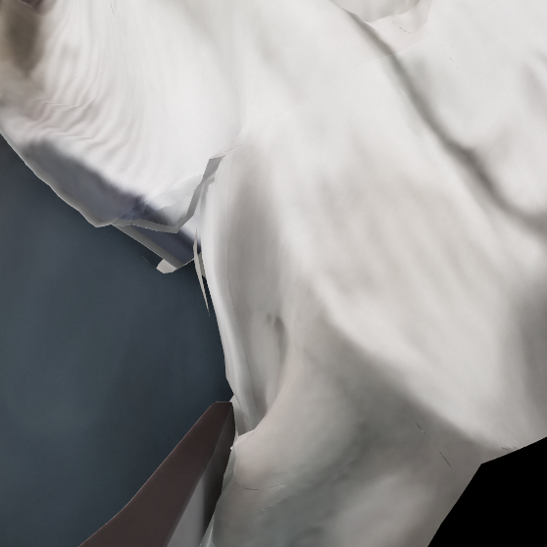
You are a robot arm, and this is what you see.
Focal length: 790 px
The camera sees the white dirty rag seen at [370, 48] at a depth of 4 in.
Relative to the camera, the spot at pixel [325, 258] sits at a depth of 4 in.
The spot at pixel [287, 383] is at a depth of 4 in.
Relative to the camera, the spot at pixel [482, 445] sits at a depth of 4 in.
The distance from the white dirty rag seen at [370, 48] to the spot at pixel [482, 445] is 2 in.
